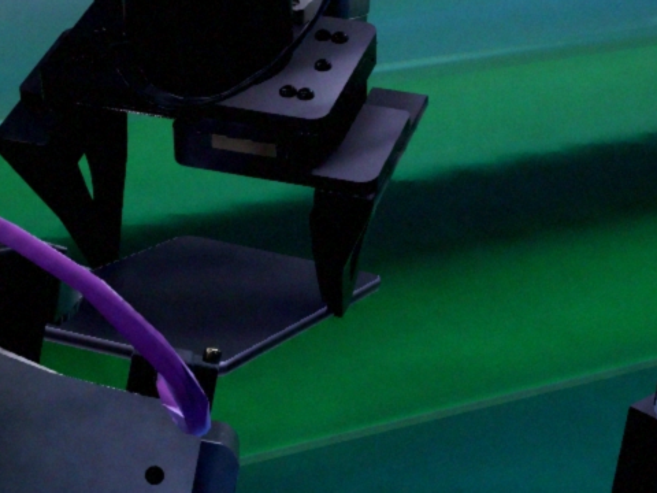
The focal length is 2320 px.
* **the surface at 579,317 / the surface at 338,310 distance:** 12.6 inches
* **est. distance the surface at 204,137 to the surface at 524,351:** 13.9 inches
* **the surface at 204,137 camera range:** 30.2 inches
